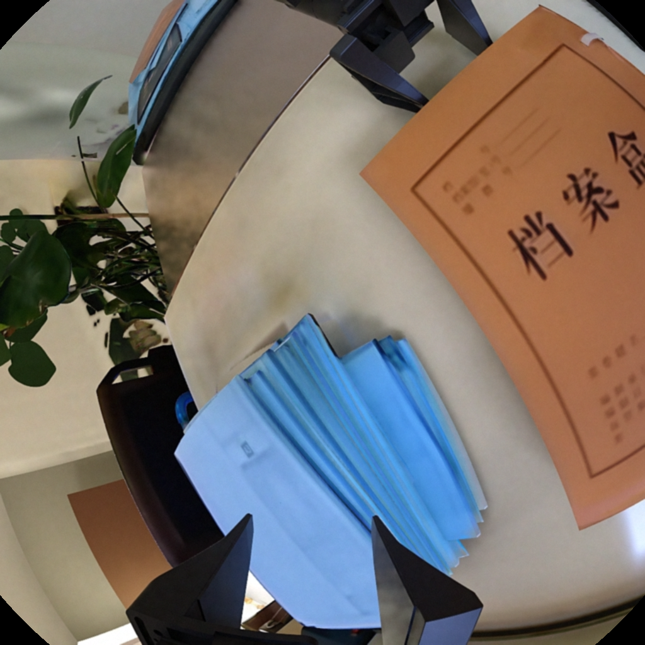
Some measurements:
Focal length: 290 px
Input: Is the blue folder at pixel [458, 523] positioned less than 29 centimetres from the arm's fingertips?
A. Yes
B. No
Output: A
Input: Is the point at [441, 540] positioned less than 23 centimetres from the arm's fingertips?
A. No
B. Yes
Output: B
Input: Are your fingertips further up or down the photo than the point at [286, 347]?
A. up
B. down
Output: B
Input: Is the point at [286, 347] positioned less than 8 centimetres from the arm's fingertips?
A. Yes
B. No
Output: B
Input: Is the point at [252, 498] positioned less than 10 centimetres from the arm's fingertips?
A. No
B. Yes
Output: A
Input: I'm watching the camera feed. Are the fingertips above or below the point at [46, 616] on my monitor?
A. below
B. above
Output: B
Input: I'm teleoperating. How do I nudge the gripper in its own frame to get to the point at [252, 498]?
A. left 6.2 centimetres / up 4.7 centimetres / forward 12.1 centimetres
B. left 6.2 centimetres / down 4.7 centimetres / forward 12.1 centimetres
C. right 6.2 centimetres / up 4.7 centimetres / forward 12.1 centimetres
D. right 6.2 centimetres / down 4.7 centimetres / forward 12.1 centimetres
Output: B
